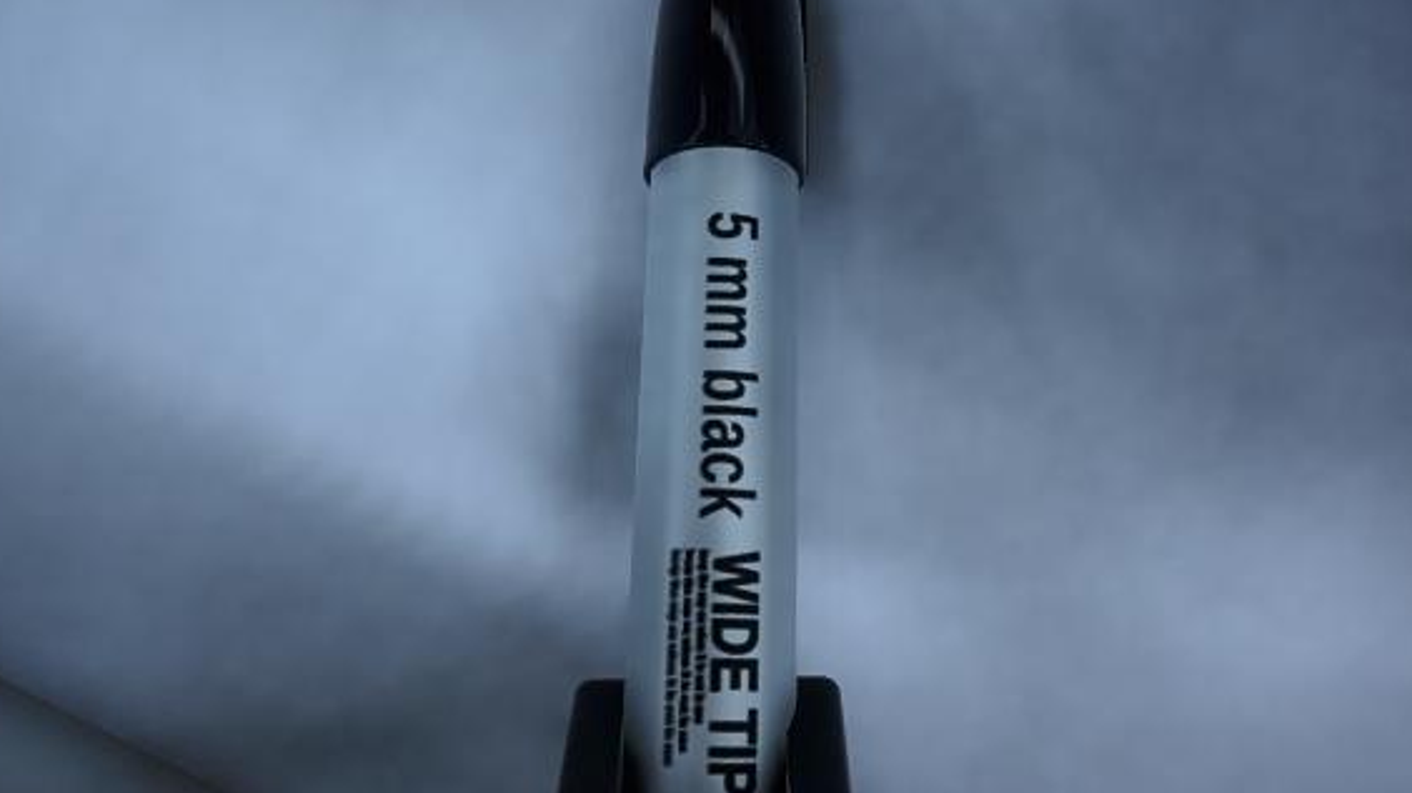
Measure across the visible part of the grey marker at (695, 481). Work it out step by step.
Physical size: about 2.0 cm
Edges: (636, 480), (795, 484)
Apparent size = sqrt((795 - 636)^2 + (484 - 480)^2) = 159 px
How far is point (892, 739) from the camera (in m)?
0.177
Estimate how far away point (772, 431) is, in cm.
12.6
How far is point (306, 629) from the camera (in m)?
0.178
